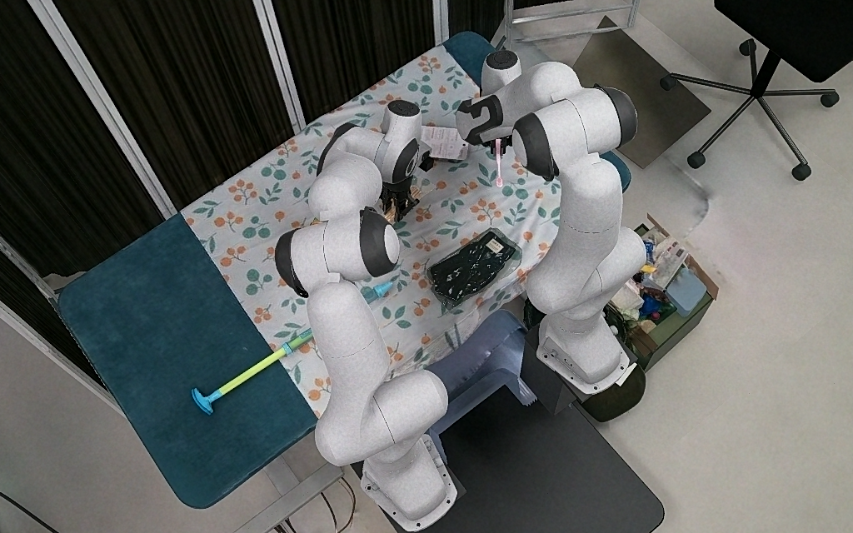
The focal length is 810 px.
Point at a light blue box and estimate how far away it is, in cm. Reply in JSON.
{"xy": [685, 292], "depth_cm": 246.3}
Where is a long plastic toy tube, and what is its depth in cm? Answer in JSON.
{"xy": [300, 340], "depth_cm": 192.0}
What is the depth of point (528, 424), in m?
2.393
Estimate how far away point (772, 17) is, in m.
2.596
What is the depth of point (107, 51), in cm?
203.4
